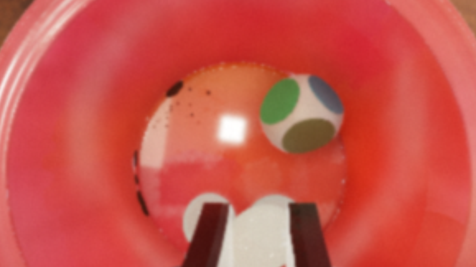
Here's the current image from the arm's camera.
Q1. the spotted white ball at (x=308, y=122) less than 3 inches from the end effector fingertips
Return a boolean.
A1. True

